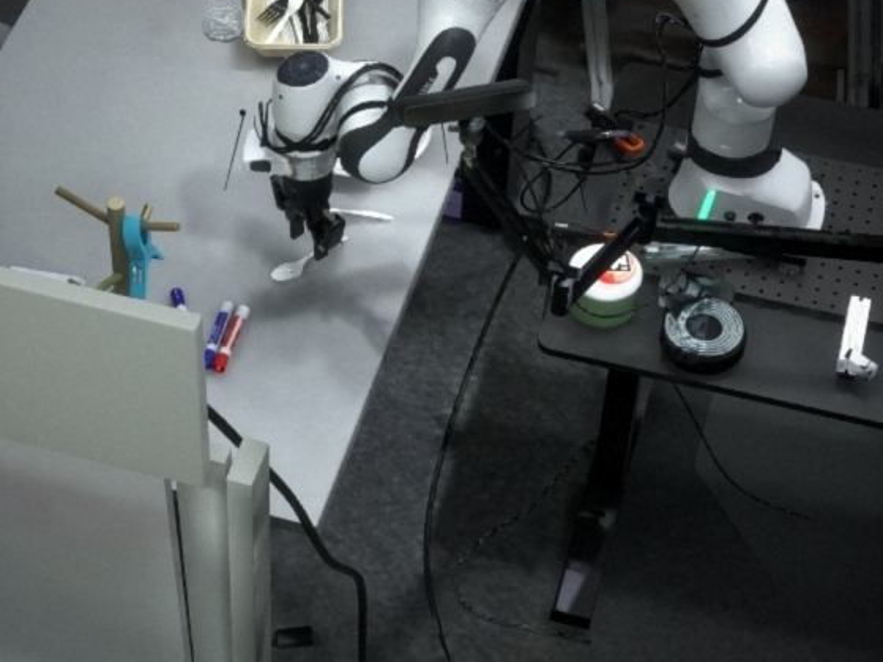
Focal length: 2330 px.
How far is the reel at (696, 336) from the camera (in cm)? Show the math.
Real size ≈ 12.1 cm
Opposite edges: (659, 334), (747, 339)
Size in the image = √((747 − 659)² + (339 − 334)²) = 88 px
Depth = focal length × real size ÷ size in the image = 2330 × 12.1 ÷ 88 = 320.4 cm
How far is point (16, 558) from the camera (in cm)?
226.6
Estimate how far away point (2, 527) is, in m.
2.231
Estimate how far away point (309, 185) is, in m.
3.223
